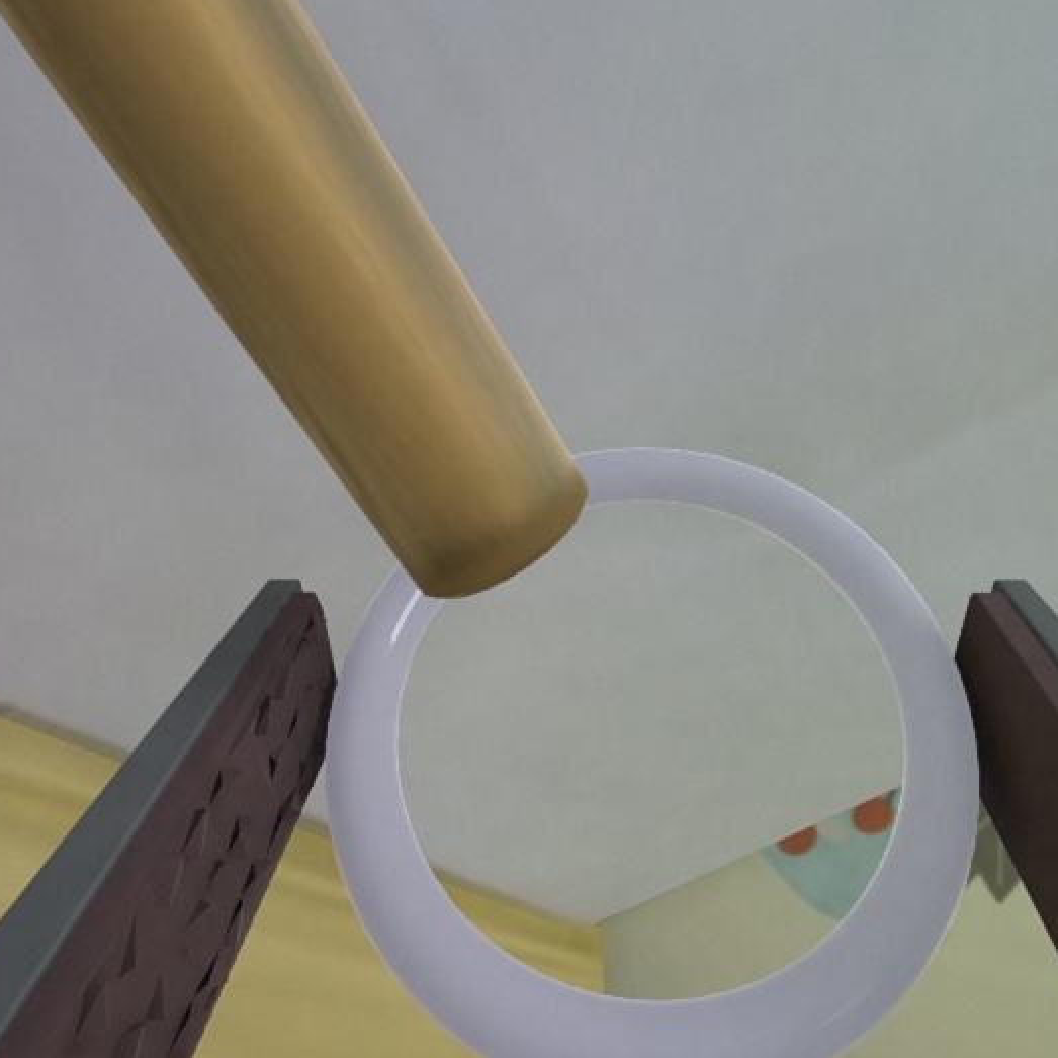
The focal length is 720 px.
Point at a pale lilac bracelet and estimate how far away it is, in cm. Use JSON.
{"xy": [779, 1040], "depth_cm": 6.0}
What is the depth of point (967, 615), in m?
0.081
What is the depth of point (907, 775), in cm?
7.7
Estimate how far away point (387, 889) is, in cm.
6.7
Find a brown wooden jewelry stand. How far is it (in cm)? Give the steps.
Pixel: (367, 314)
Edge pixels: (145, 213), (339, 72)
Apparent size = sqrt((339 - 145)**2 + (213 - 72)**2) = 240 px
True size ~ 1.7 cm
Distance = focal length * true size / apparent size = 720 * 1.7 / 240 = 5.1 cm
